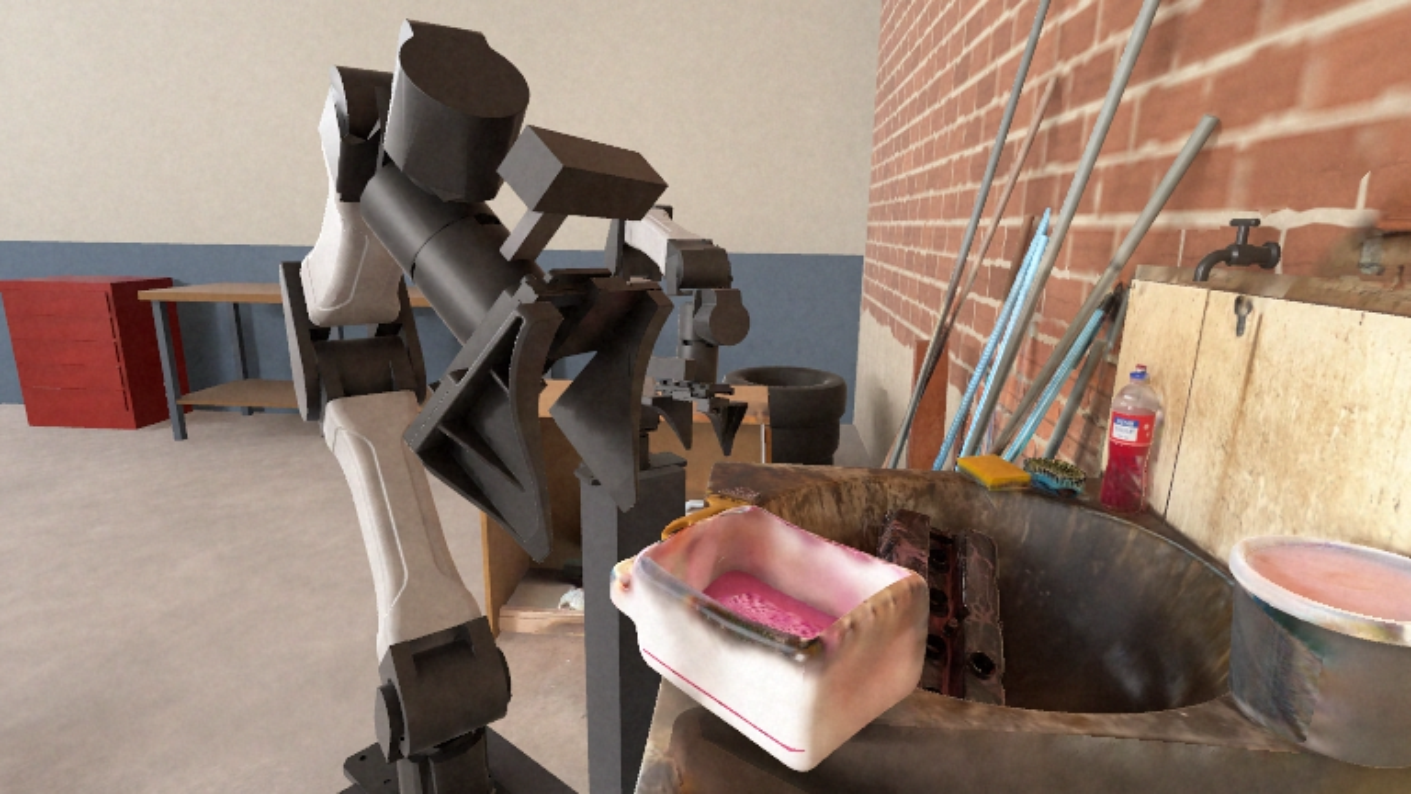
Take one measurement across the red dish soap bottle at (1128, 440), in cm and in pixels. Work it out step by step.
True span ≈ 19.9 cm
Endpoints: (1117, 512), (1138, 384)
Span in the image = √((1138 - 1117)² + (512 - 384)²) = 130 px
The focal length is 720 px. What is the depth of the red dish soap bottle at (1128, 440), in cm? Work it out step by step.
Depth = focal length × true span / span in the image = 720 × 19.9 / 130 = 110.2 cm
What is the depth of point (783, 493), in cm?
117.3
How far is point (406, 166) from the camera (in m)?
0.33
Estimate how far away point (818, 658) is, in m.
0.54
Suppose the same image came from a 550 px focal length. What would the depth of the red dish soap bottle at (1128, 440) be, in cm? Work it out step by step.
Depth = focal length × true span / span in the image = 550 × 19.9 / 130 = 84.2 cm
